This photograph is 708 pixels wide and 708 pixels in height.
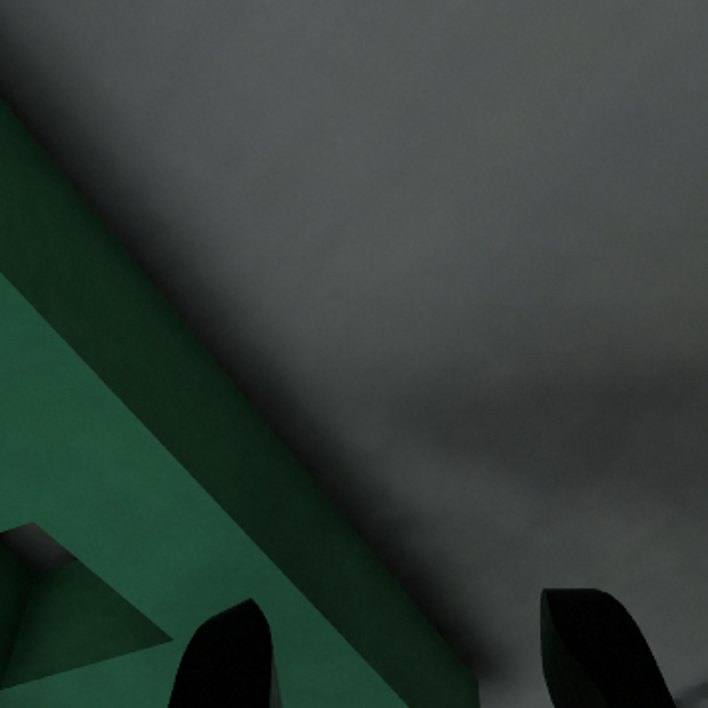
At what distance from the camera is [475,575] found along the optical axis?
0.185 metres

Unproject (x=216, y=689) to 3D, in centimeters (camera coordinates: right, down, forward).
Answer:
(-1.4, 3.4, 10.7)

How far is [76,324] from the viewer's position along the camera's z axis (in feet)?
0.379

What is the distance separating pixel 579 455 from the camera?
161 mm

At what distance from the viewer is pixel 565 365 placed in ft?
0.480

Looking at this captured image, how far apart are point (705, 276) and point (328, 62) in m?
0.060

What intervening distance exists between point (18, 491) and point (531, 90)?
81mm

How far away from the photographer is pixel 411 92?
4.50 inches

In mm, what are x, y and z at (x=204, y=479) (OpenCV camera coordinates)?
(-19, 16, 132)

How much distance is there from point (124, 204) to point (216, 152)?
15 millimetres

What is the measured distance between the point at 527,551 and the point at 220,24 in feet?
0.360

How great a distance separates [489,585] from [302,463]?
0.048m

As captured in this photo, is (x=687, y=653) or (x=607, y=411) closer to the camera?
(x=607, y=411)

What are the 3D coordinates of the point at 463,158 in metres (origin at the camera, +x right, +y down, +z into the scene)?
(0.014, -0.024, 0.121)

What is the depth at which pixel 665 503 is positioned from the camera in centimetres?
16.9

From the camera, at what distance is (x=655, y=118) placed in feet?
0.381

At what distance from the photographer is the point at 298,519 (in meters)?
0.153

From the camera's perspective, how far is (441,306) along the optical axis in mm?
138
